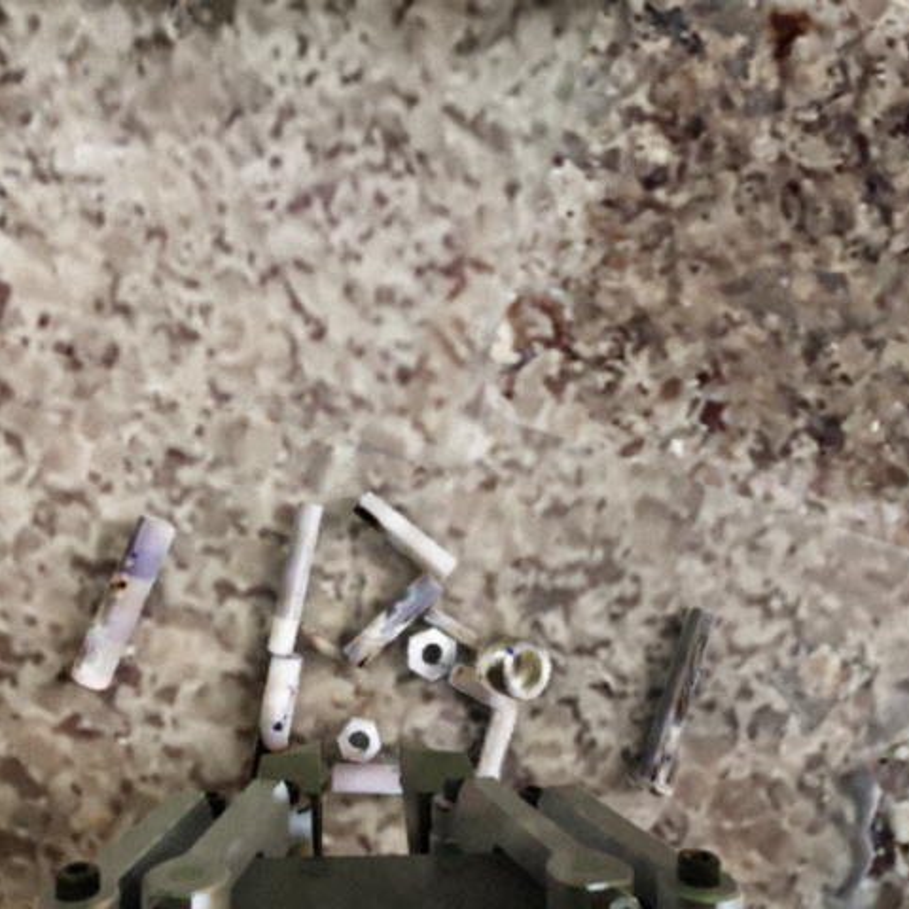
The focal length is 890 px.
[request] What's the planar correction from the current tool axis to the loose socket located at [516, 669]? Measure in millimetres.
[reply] Aligning the claw with the loose socket located at [516, 669] in gripper coordinates takes 42 mm to the right and 18 mm up.
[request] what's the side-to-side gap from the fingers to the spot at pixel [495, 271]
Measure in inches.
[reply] Approximately 1.5 in to the right.
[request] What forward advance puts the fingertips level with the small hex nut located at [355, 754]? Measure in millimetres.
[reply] 6 mm more.
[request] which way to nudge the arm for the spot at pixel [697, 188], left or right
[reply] That's right.
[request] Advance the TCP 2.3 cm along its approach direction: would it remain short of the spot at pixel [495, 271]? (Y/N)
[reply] N
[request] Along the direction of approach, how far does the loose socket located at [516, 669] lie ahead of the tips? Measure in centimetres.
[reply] The loose socket located at [516, 669] is 0.6 cm ahead.
